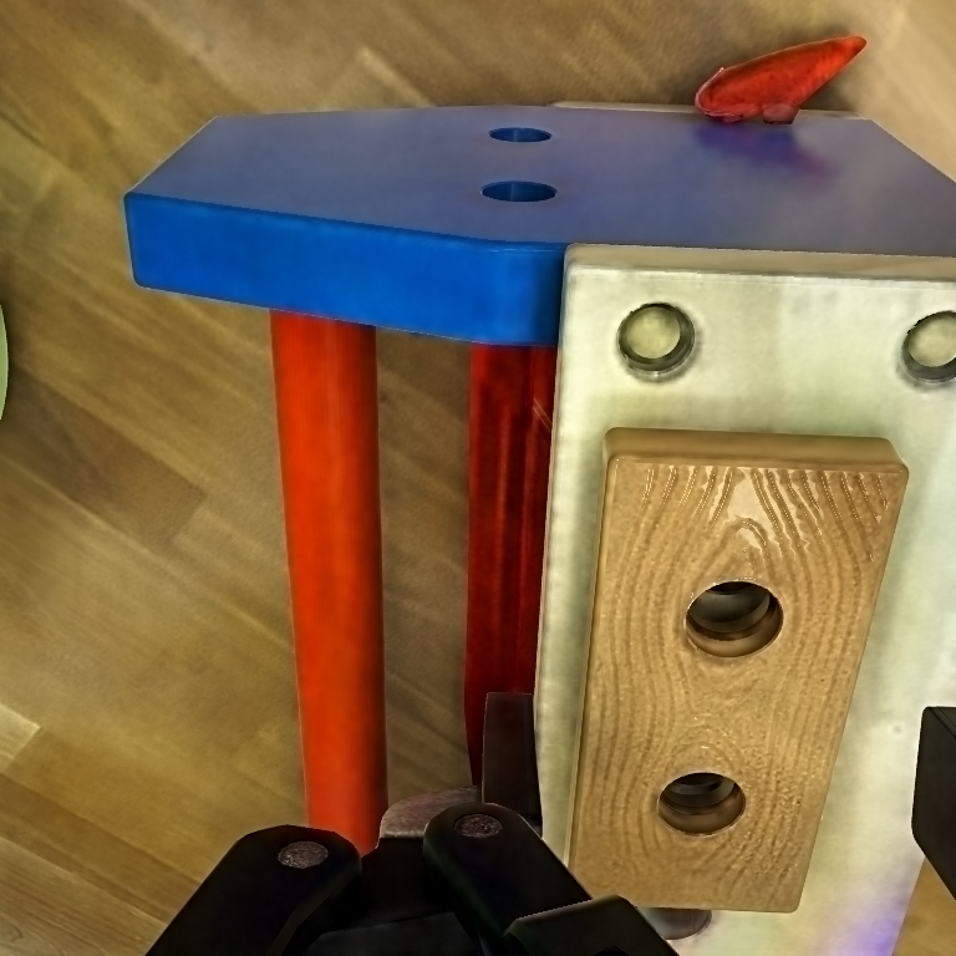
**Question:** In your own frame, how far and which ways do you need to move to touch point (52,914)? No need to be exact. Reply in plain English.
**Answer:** 20 cm left, 16 cm down and 19 cm forward to get there.

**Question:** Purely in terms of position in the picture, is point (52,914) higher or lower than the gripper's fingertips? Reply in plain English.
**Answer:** In the picture, point (52,914) appears lower than the gripper's fingertips.

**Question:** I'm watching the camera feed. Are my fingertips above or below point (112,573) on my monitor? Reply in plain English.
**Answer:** The fingertips appear below point (112,573) in the image.

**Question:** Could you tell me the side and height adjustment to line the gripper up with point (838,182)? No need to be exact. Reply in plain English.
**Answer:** About 2 cm right and 9 cm up.

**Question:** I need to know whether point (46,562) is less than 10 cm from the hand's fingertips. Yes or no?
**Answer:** No

